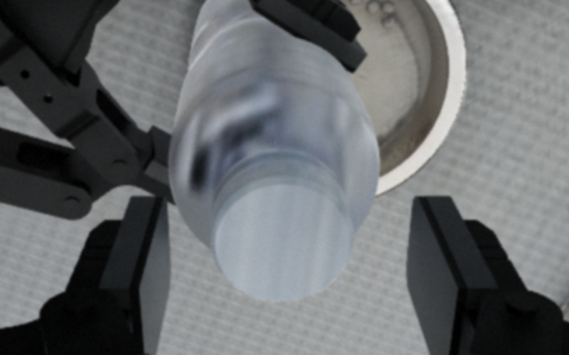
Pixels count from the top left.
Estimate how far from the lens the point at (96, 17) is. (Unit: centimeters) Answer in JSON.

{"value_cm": 21.1}

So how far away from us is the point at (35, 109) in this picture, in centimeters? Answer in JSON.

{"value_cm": 21.3}

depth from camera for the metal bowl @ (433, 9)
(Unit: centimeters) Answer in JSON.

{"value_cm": 37.8}

